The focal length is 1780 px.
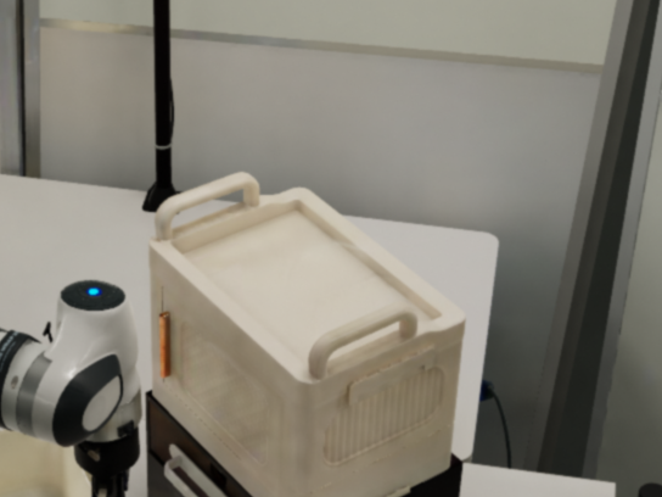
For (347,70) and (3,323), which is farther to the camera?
(347,70)

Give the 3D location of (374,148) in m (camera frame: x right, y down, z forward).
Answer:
(0.075, -0.174, 3.075)

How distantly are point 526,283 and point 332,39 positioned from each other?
0.593 metres

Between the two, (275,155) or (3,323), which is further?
(275,155)

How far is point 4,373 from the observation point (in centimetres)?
184.5

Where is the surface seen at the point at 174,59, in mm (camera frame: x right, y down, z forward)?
(-266, -321, 3011)

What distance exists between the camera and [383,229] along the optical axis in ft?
10.046

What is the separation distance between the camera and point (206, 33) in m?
2.974

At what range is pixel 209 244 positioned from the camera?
2256mm

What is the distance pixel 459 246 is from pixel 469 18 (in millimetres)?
391

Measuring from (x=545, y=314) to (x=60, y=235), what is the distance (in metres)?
0.894

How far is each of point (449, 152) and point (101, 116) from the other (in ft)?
1.996

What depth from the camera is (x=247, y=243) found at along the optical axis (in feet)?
7.419

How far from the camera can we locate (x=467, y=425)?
2.651 m

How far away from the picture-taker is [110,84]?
3.052 metres

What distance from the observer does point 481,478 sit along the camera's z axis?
2.559 m

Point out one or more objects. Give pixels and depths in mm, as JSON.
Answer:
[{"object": "cream handled box", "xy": [287, 475], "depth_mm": 2106}]

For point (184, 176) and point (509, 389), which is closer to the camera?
point (184, 176)
